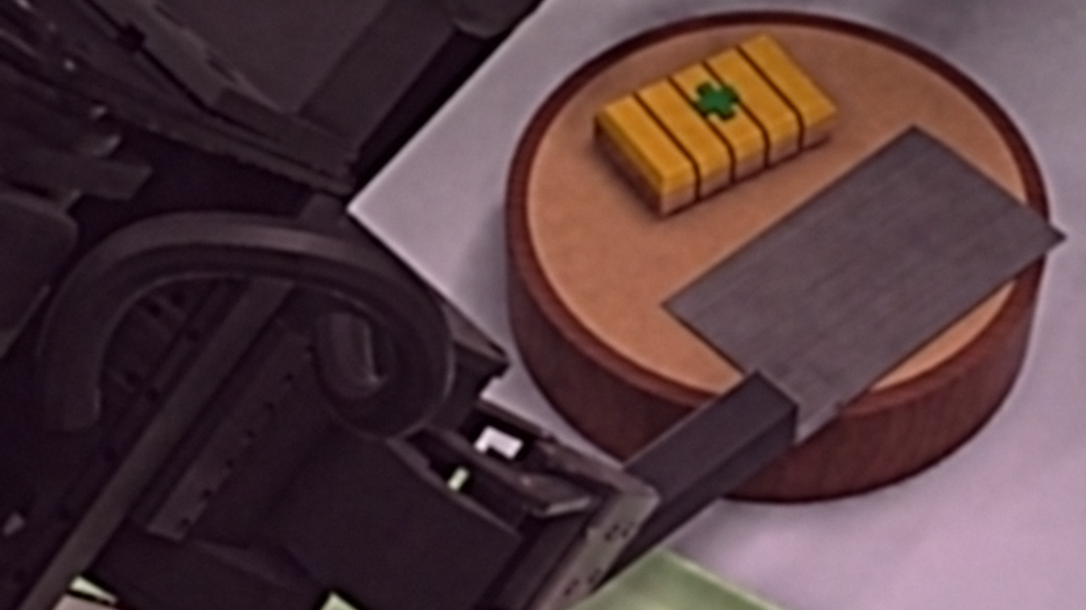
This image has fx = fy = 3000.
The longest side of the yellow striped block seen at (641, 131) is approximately 54 millimetres.
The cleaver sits 754 millimetres from the camera.
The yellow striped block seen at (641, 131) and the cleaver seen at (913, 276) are 78 millimetres apart.
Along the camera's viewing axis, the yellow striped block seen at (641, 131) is 762 millimetres out.
